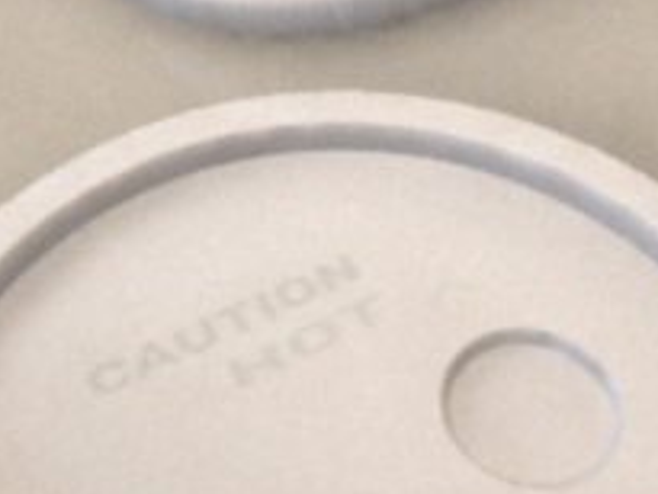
Let me know the depth of the point at (550, 425). Round it.
Answer: Close to 10cm.
How much distance separates the camera from the point at (65, 40)? Round it.
Answer: It's 16cm away.
what's the real distance the point at (133, 8) to the point at (550, 425)
Round it.
Answer: About 9cm.
Which sits in front relative to the camera, the point at (133, 8) or the point at (579, 408)?
Answer: The point at (579, 408), I think.
I want to know how far the point at (608, 485) is from the camera. Round it.
Answer: It's roughly 9cm from the lens.
Checking: how far is the point at (319, 412) from my camera right now? Round it.
Answer: Depth: 9cm.
How far is the point at (653, 312) from me, looking through this camera? Round it.
Answer: Maybe 10cm.
